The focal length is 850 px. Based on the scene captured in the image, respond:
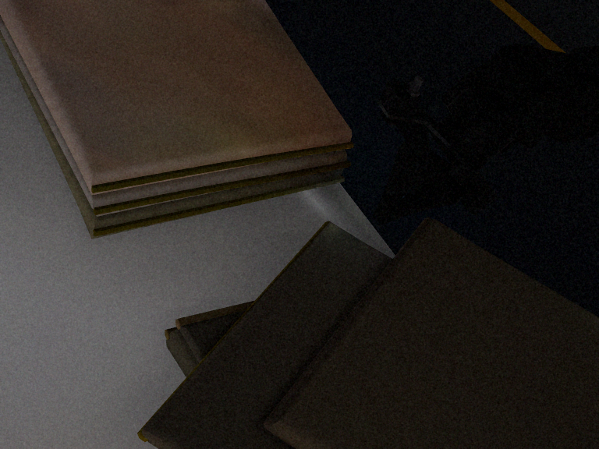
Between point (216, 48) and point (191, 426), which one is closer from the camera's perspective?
point (191, 426)

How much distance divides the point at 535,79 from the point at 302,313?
0.317m

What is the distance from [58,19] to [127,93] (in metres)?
0.163

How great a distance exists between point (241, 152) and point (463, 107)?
1.129 feet

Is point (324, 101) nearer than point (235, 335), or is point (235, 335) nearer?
point (235, 335)

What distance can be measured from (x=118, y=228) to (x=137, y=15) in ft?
1.120

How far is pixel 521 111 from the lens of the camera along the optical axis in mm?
728

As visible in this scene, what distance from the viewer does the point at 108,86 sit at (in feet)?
3.386

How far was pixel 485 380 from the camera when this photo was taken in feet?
2.657

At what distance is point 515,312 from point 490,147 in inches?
8.35

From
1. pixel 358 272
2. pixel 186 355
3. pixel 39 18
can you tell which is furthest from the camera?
pixel 39 18

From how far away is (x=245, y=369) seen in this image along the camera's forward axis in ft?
2.562

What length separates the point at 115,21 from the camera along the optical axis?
1134 mm

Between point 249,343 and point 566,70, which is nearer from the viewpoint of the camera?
point 566,70

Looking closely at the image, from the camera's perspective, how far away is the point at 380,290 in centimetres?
85.8

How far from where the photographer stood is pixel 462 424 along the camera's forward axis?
30.15 inches

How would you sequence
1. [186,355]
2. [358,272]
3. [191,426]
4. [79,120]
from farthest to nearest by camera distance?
[79,120], [358,272], [186,355], [191,426]

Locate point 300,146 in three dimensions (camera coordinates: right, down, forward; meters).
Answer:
(0.001, -0.098, 1.068)

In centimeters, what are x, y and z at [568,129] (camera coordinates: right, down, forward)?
(24.4, -8.6, 77.3)

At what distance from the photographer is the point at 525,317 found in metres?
0.884

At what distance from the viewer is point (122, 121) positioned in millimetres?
994

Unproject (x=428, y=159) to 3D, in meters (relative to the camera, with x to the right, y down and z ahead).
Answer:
(0.115, -0.058, 0.758)

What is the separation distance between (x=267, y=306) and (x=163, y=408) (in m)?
0.161
